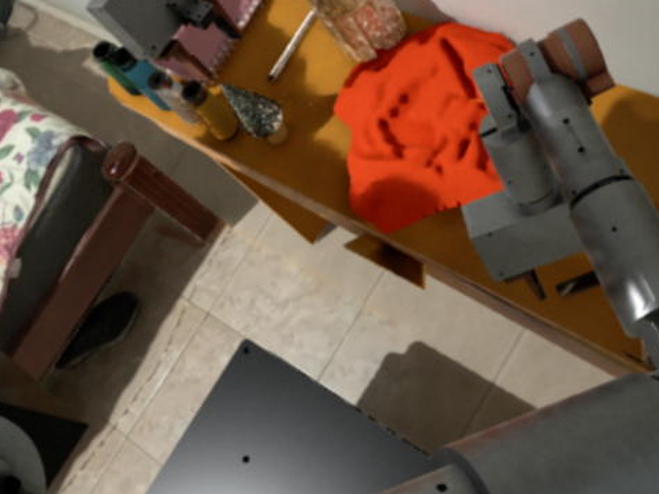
Report the depth value at the miniature green frosted tree at (251, 105).
a) 2232 mm
b) 526 mm
c) 1083 mm
d) 255 mm

c

Work out how far the speckled beige container at (377, 21) is from the camera's viewpoint.
a) 2178 mm
b) 1078 mm

b

the depth at the yellow thread spool at (209, 110)?
a) 609 mm
b) 1137 mm
c) 2121 mm

b

i need the depth for pixel (418, 458)
a) 870 mm
b) 1322 mm

b

Give the depth of pixel (393, 198) relative to the camera.
a) 1008 mm
b) 351 mm
c) 498 mm
d) 709 mm

a

If I drew a straight line from the miniature green frosted tree at (251, 105) to pixel (418, 458), how long would it be?
a) 627 mm
b) 1227 mm

a

